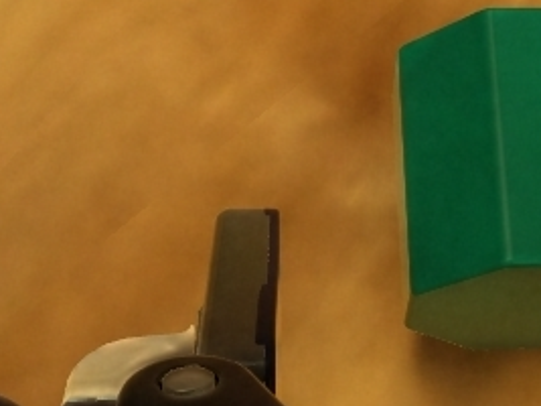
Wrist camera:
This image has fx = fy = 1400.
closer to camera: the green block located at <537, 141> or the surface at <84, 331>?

green block located at <537, 141>

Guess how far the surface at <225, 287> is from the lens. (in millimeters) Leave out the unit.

140

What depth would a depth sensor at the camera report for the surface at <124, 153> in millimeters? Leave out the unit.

223

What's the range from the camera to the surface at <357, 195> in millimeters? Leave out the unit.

220

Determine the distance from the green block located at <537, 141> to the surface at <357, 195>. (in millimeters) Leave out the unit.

44

